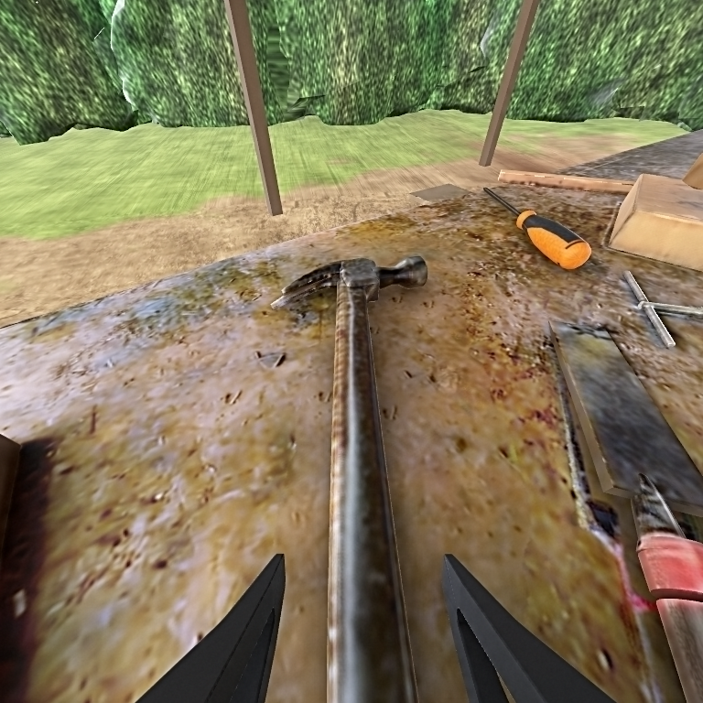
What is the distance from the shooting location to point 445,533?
0.138 meters

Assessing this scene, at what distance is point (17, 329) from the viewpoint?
0.788 feet

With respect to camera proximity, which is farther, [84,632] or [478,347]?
[478,347]

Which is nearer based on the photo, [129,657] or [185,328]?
[129,657]

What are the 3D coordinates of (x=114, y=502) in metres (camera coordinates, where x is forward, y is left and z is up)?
(0.149, 0.123, -0.078)

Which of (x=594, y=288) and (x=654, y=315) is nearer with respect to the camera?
(x=654, y=315)

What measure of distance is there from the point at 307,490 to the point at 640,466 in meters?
0.170

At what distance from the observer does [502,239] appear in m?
0.346

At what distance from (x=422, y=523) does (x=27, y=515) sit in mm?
199

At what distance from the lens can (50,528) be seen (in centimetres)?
14.1

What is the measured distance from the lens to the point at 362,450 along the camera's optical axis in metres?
0.145

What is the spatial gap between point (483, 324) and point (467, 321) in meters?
0.013

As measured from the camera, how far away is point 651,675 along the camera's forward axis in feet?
0.350

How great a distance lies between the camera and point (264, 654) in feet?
0.277

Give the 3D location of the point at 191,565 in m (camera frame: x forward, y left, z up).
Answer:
(0.130, 0.073, -0.098)

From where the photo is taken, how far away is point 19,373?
0.208m

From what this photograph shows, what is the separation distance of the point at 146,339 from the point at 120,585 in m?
0.168
